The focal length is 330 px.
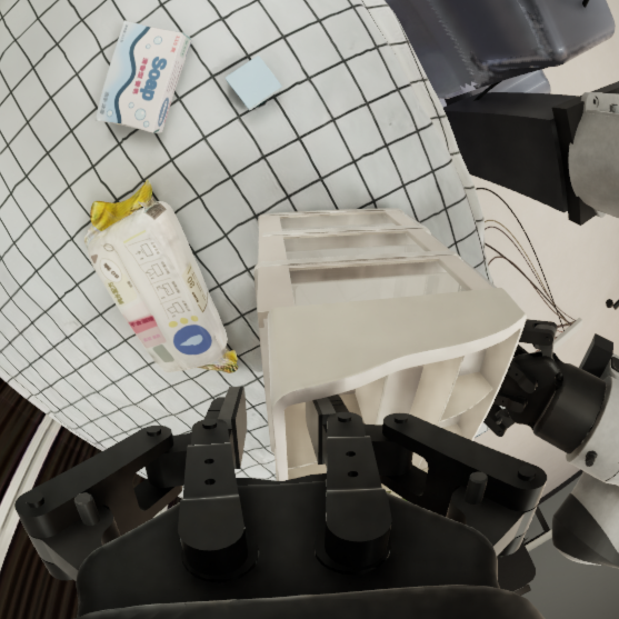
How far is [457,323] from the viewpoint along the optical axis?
0.159 m

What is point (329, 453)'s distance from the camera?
8.0 centimetres

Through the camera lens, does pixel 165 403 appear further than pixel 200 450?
Yes

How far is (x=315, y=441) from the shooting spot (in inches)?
4.97

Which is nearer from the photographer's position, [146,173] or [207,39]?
[207,39]

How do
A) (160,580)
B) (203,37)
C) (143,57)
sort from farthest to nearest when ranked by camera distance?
(203,37), (143,57), (160,580)

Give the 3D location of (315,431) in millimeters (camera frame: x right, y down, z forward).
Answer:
(3, 48, 126)

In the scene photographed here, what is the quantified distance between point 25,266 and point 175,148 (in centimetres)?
24.8

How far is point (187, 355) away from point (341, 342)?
245 millimetres

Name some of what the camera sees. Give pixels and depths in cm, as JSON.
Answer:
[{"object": "light blue cube", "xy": [247, 83], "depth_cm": 22.9}, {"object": "soap box", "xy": [140, 60], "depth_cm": 20.0}]

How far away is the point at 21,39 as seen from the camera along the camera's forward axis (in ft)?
0.555

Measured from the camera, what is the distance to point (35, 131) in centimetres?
23.1

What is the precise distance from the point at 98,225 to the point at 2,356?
1.098ft

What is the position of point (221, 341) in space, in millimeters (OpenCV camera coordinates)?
(-95, 36, 354)

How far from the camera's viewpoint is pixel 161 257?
28.2 centimetres

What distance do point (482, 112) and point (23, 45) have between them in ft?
2.139

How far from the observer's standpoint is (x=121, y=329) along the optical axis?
37.4cm

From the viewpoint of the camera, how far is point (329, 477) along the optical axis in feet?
0.229
